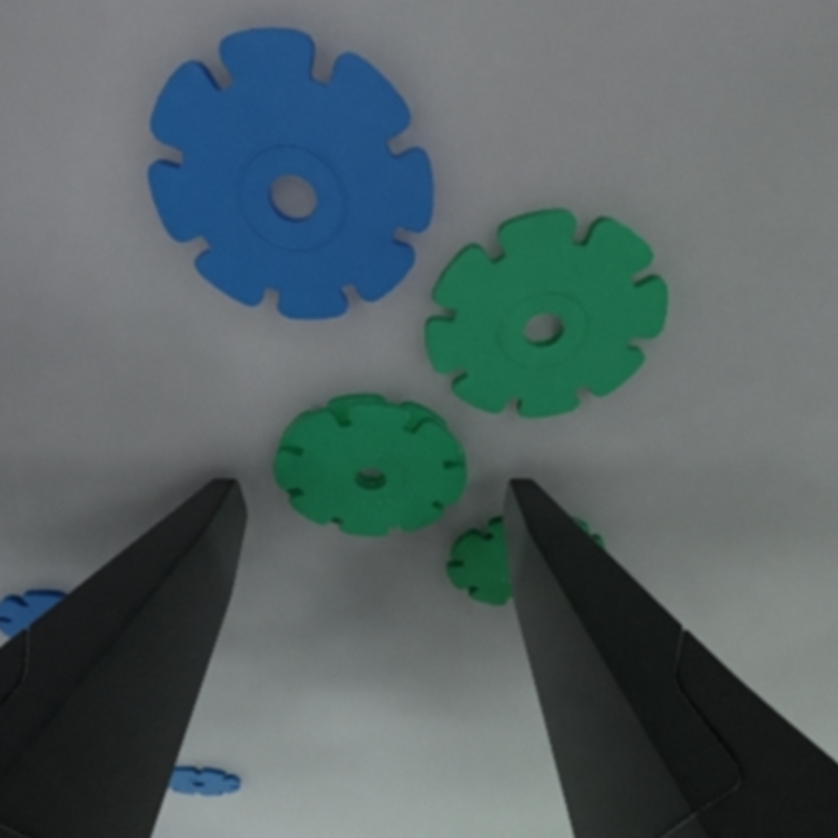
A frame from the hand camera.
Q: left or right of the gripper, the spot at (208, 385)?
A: Confirmed: left.
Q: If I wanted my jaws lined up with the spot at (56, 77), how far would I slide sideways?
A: 32 mm to the left, roughly.
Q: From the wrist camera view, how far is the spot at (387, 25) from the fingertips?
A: 66 mm in a straight line.
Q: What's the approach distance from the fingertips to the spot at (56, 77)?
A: 5 mm.
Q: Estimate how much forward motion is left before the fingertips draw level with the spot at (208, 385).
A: About 5 mm.
